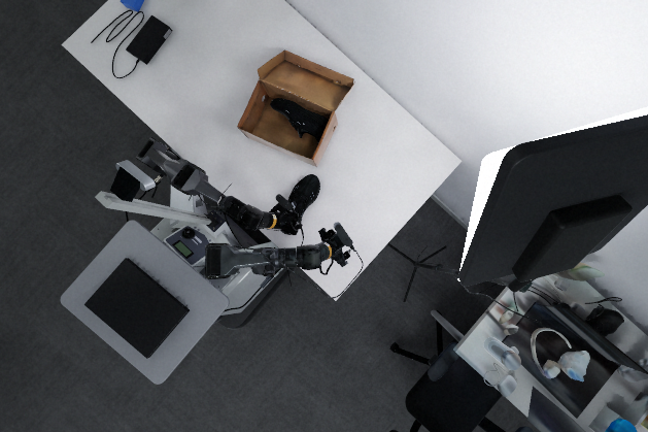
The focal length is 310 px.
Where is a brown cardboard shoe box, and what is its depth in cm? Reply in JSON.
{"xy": [327, 93], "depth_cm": 127.0}
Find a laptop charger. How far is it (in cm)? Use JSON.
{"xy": [145, 50], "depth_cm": 130.3}
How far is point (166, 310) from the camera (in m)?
1.188
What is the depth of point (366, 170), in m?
1.325
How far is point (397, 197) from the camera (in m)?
1.321
